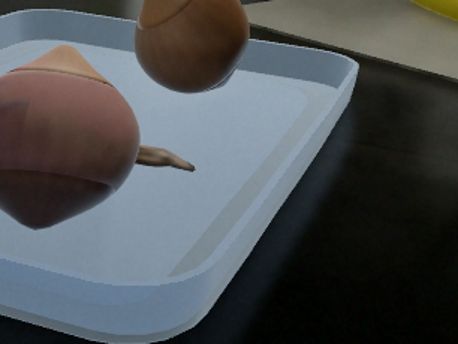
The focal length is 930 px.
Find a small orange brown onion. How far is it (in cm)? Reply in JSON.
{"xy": [189, 29], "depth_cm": 27.9}
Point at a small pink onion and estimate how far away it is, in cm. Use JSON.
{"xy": [48, 133], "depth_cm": 18.0}
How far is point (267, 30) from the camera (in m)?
0.423
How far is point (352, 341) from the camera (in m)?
0.172
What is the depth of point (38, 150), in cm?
18.0
